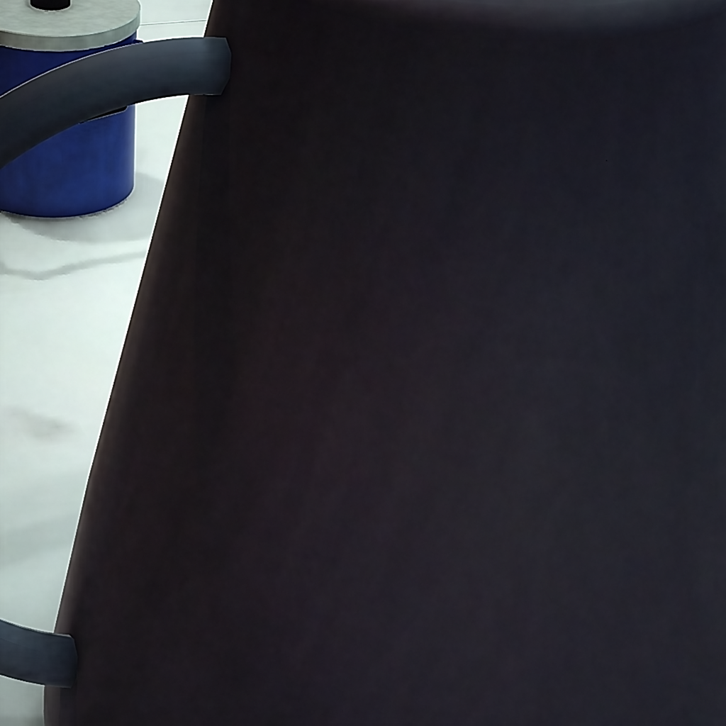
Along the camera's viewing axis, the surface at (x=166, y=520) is 35.0cm out.
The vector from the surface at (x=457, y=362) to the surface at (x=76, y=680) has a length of 10.7cm.
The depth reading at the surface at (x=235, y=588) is 34.2cm.
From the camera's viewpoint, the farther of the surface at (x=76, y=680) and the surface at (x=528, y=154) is the surface at (x=76, y=680).
